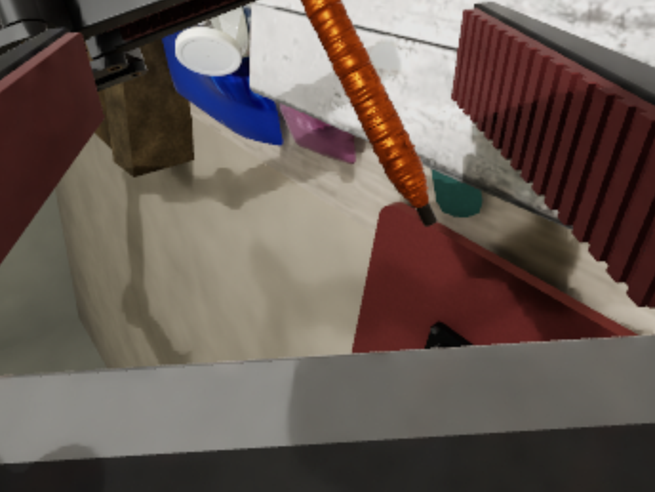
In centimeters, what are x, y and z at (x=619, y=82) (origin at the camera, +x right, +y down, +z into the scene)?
(3.8, -2.2, 6.4)

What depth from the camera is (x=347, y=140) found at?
74.2 cm

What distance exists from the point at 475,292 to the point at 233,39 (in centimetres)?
52.2

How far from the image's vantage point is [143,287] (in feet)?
6.34

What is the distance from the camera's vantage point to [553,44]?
0.08m

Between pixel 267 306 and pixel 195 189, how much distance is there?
386 millimetres

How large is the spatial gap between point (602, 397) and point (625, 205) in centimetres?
4.5

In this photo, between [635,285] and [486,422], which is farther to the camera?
[635,285]

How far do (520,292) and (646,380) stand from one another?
64.0 cm

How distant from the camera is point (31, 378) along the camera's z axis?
27 mm

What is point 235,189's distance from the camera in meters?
1.13

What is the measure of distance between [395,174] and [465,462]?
0.438 feet

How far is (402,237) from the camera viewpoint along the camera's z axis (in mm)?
735

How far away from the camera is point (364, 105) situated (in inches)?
5.77

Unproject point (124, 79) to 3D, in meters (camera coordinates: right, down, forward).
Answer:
(-0.086, -0.071, 0.182)

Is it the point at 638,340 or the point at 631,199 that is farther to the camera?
the point at 631,199

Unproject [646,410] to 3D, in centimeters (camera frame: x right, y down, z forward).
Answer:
(1.6, 0.8, 2.7)

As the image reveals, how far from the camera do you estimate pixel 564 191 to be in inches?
2.93

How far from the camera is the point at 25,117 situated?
2.85 inches
